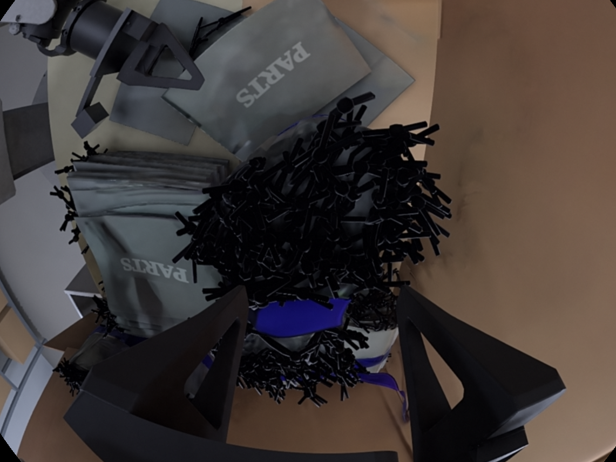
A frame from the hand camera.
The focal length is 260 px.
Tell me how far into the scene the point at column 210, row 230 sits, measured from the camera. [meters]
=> 0.151 meters.
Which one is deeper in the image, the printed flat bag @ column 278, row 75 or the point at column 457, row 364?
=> The printed flat bag @ column 278, row 75.
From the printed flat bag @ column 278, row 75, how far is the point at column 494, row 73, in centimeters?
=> 24.2 centimeters.
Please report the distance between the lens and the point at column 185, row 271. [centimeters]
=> 25.4 centimeters.
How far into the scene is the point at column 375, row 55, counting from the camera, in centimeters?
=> 26.4 centimeters.
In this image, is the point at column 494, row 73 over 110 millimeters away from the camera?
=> Yes.
